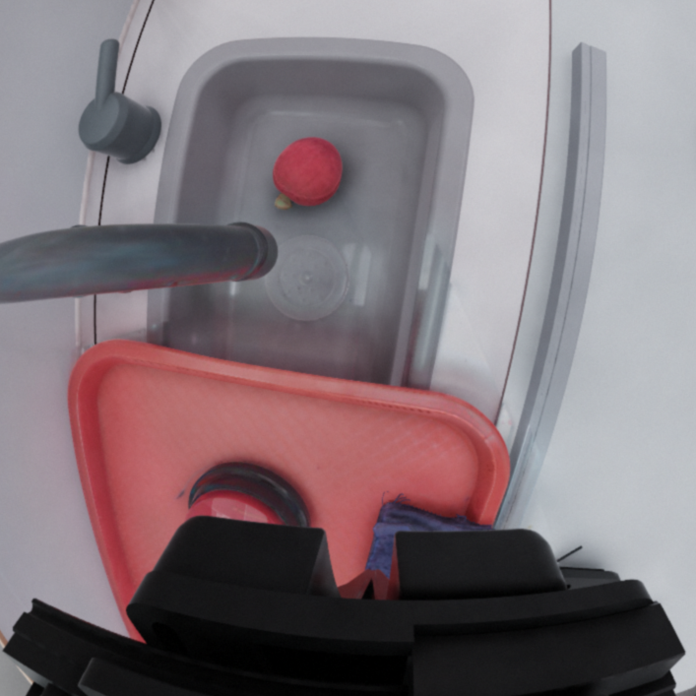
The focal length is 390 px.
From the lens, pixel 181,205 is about 218 mm away.
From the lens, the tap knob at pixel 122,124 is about 172 mm away.
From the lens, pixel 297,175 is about 222 mm away.
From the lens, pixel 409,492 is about 230 mm away.
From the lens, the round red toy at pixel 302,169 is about 220 mm away.
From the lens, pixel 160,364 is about 216 mm away.
